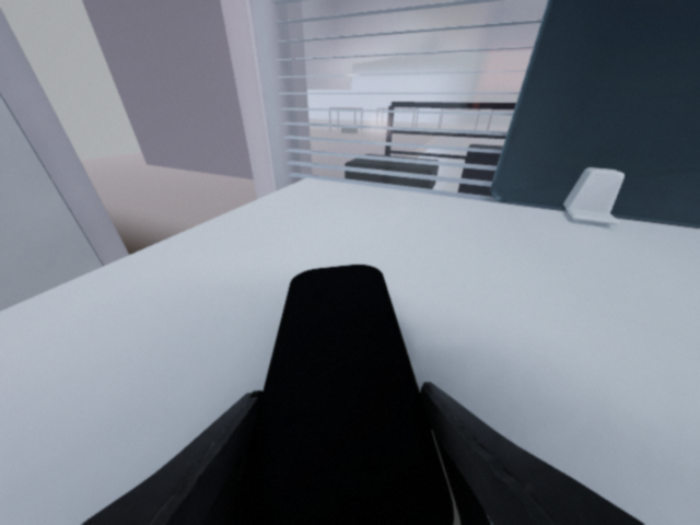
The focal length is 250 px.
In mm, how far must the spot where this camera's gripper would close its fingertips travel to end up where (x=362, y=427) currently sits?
24

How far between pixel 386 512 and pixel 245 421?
42 millimetres

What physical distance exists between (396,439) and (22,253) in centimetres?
135.8

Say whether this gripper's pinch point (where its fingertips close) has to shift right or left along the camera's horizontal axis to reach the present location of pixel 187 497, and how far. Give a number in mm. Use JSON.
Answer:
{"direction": "left", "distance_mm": 26}

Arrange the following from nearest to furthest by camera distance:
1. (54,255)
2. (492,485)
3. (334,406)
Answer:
(492,485), (334,406), (54,255)

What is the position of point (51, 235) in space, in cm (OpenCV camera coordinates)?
(-104.3, -9.4, 88.8)

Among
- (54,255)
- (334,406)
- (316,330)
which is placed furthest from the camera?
(54,255)

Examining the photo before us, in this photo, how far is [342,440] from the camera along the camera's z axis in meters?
0.065

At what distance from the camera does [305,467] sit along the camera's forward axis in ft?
0.203

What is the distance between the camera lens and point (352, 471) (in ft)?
0.199

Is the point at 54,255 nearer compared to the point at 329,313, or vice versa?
the point at 329,313

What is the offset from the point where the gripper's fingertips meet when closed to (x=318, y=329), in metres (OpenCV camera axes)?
(-0.009, -0.024, 0.007)

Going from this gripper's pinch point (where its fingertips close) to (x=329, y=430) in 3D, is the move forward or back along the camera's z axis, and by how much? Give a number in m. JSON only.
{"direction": "back", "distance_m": 0.022}

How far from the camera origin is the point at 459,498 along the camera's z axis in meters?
0.068

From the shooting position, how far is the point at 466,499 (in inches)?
2.68

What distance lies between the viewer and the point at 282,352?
0.092 meters

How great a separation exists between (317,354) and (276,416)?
0.021 m

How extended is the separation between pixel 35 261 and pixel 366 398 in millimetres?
1358

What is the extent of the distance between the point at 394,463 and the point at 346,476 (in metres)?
0.012

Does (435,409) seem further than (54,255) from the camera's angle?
No

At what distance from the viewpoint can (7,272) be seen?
0.836 m

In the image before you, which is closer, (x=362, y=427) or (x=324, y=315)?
(x=362, y=427)

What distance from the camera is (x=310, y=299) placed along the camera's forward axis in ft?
0.370

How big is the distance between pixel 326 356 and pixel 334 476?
32 millimetres

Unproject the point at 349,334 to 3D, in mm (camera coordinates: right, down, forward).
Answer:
(0, 26, 94)

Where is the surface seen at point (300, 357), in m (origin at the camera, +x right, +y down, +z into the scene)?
(-0.017, 0.033, 0.087)

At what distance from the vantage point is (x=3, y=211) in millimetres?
790
